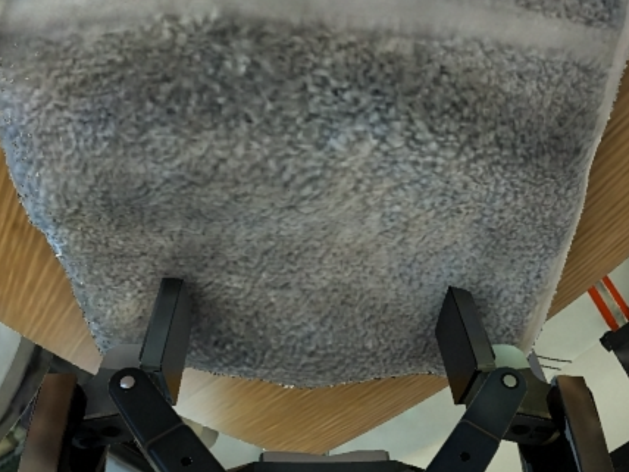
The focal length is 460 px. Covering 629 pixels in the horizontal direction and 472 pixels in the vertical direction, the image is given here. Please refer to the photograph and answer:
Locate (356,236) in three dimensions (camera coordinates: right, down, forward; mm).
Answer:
(12, 0, 134)

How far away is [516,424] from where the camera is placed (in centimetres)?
11.2

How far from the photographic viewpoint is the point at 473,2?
3.52 inches

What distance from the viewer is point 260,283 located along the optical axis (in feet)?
0.472

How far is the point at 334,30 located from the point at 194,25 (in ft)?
0.101

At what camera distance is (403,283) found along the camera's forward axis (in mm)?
147

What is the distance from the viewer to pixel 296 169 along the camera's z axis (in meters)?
0.109

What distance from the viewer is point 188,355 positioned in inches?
6.20

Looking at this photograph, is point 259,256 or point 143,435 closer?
point 143,435

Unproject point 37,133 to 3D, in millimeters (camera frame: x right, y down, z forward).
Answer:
(-69, -26, 97)

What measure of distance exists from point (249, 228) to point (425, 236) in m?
0.052

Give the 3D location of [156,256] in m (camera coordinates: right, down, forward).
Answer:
(-0.049, 0.006, 0.135)

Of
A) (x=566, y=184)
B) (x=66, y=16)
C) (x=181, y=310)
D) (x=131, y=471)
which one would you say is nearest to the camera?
(x=66, y=16)

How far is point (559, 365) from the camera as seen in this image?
55.77 inches

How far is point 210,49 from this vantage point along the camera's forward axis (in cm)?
9.4

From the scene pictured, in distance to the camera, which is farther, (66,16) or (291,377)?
(291,377)

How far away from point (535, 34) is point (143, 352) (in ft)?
0.435

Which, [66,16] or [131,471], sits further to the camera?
[131,471]

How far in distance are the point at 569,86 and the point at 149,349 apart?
135 millimetres

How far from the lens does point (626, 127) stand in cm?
12.7

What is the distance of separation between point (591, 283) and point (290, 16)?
0.161 m

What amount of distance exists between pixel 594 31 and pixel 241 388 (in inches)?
7.78

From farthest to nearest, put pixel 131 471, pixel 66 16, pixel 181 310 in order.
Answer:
pixel 131 471 > pixel 181 310 > pixel 66 16
